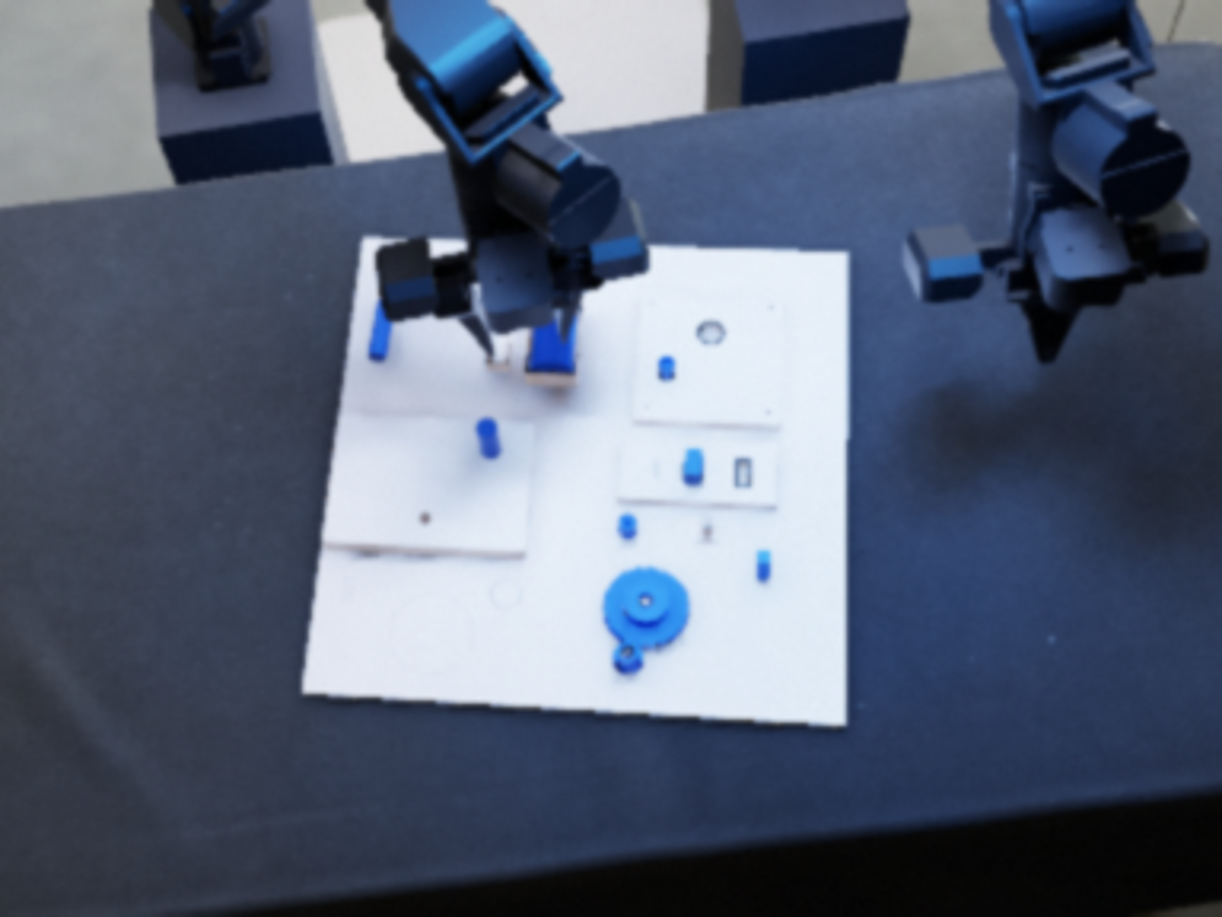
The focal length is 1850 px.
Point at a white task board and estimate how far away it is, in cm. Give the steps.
Pixel: (482, 600)
Edge pixels: (331, 461), (845, 490)
Apparent span = √((845 − 331)² + (490 − 461)²) = 515 px
Actual span ≈ 38.1 cm
Distance = focal length × actual span / apparent span = 1850 × 38.1 / 515 = 136.9 cm
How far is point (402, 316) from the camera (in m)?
1.269
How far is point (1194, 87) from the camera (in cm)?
148.6
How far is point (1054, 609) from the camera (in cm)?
130.6
